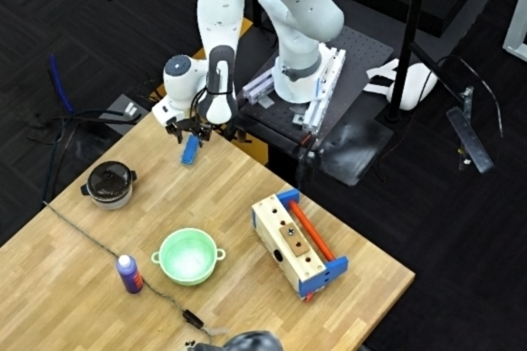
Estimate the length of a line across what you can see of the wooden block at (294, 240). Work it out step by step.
Real span ≈ 9.1 cm
Opposite edges: (285, 225), (303, 254)
Apparent span = √((303 − 285)² + (254 − 225)²) = 34 px
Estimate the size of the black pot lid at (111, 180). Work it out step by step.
Real span ≈ 12.2 cm
Opposite edges: (88, 180), (132, 180)
Apparent span = 132 − 88 = 44 px
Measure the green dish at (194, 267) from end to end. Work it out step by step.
Real span ≈ 15.4 cm
Opposite edges: (169, 276), (208, 235)
Apparent span = √((208 − 169)² + (276 − 235)²) = 57 px
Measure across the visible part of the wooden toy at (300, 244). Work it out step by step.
Real span ≈ 27.0 cm
Opposite edges: (268, 196), (327, 284)
Apparent span = √((327 − 268)² + (284 − 196)²) = 106 px
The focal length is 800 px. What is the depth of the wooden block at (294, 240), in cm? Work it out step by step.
Depth = focal length × real span / apparent span = 800 × 9.1 / 34 = 214.1 cm
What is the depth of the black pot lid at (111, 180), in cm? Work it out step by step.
Depth = focal length × real span / apparent span = 800 × 12.2 / 44 = 221.8 cm
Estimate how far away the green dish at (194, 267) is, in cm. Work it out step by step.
Depth = focal length × real span / apparent span = 800 × 15.4 / 57 = 216.1 cm
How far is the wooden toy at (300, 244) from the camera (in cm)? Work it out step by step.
Depth = focal length × real span / apparent span = 800 × 27.0 / 106 = 203.8 cm
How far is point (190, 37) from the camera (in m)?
3.614
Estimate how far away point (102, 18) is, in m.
3.725
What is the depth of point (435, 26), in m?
2.488
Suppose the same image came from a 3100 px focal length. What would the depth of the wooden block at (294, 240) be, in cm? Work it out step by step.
Depth = focal length × real span / apparent span = 3100 × 9.1 / 34 = 829.7 cm
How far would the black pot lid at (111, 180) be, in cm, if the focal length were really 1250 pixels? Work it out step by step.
Depth = focal length × real span / apparent span = 1250 × 12.2 / 44 = 346.6 cm
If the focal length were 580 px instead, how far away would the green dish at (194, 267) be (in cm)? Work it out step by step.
Depth = focal length × real span / apparent span = 580 × 15.4 / 57 = 156.7 cm
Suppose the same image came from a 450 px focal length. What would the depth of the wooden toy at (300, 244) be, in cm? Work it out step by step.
Depth = focal length × real span / apparent span = 450 × 27.0 / 106 = 114.6 cm
